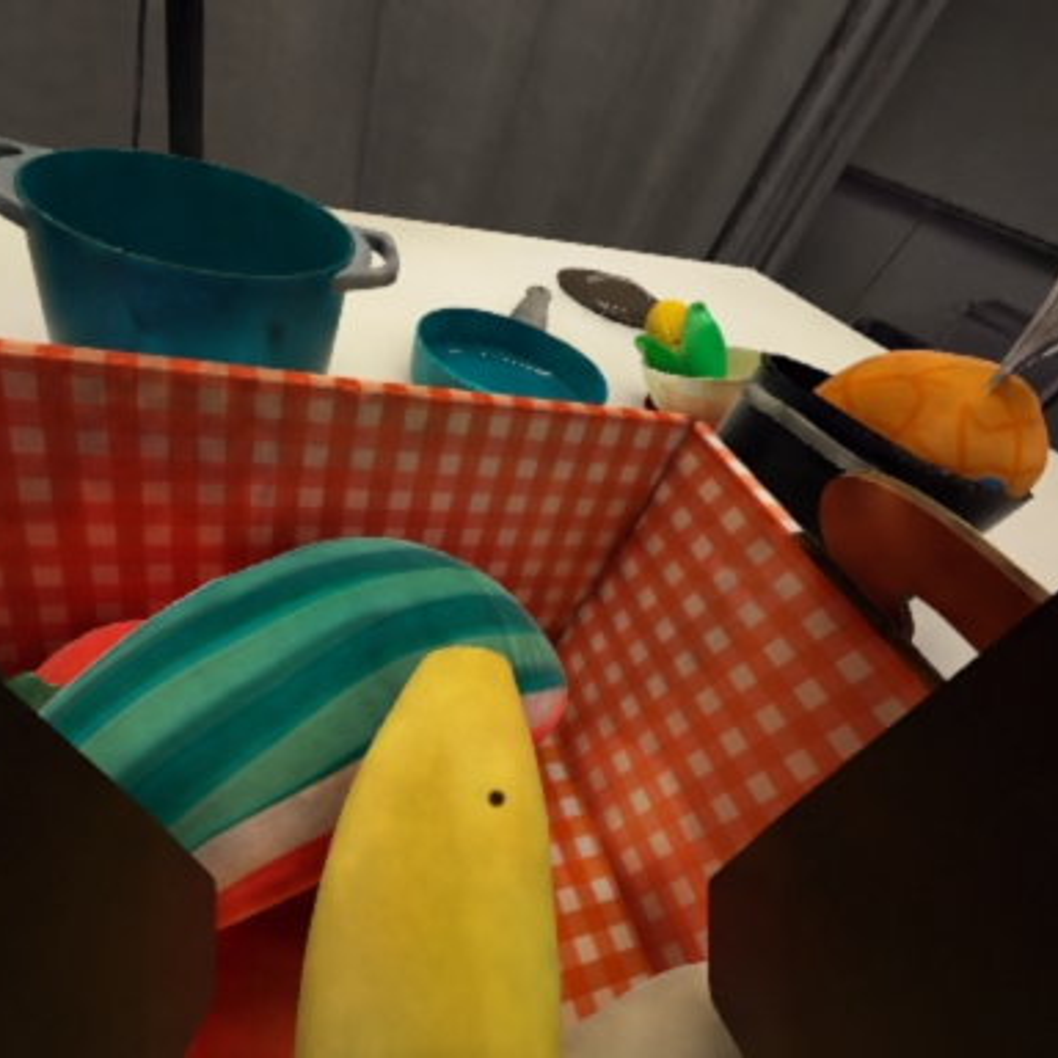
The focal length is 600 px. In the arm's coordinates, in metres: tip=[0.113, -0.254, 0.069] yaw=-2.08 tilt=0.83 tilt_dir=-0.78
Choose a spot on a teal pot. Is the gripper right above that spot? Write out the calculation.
Teal pot: pixel (238, 243)
Spot straight below the gripper: (443, 949)
Error right in the picture ≈ -0.089 m
Error up in the picture ≈ 0.280 m
Picture right, in the arm's axes = (cos(yaw), sin(yaw)) = (cos(-2.08), sin(-2.08)) = (-0.487, -0.873)
Picture up, in the arm's axes = (-sin(yaw), cos(yaw)) = (0.873, -0.487)
Move = error right × picture right + error up × picture up = -0.089 × (-0.487, -0.873) + 0.280 × (0.873, -0.487) = (0.288, -0.059) m
New position = tip + move = (0.113, -0.254) + (0.288, -0.059) = (0.401, -0.313) m
Distance to move = √(0.288² + (-0.059)²) = 0.294 m
Lined up (within 0.02 m)? 0.294 ≥ 0.02, so no
